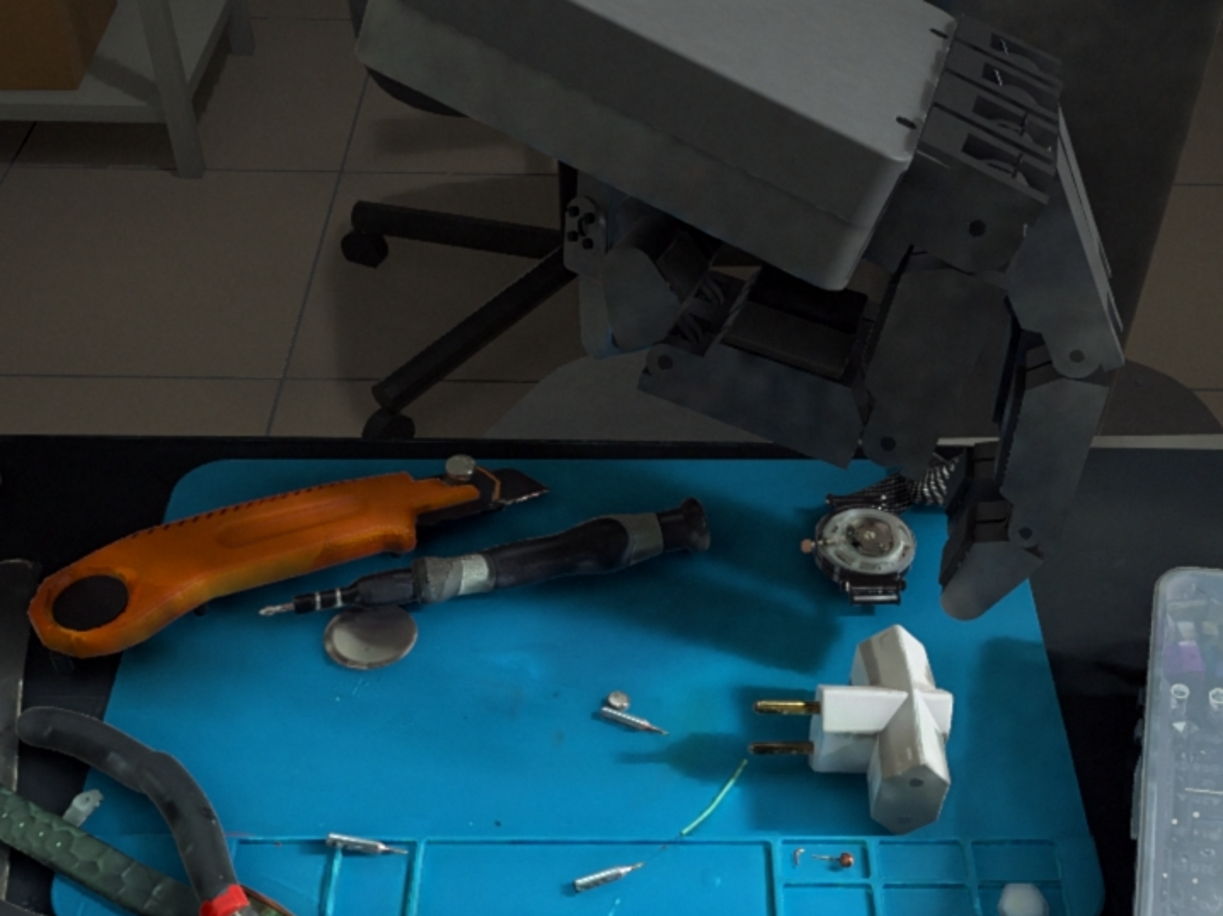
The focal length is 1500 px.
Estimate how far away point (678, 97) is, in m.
0.313
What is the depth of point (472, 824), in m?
0.433
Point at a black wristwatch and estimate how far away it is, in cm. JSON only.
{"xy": [898, 494], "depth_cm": 53.2}
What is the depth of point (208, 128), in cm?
213.3
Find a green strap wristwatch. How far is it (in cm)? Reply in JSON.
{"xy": [94, 855], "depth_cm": 41.7}
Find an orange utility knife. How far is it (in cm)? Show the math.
Location: (322, 525)
Edge pixels: (34, 628), (485, 468)
Apparent size = √((485 - 34)² + (628 - 468)²) = 479 px
True size ≈ 15.2 cm
Distance from the camera = focal length × true size / apparent size = 1500 × 15.2 / 479 = 47.6 cm
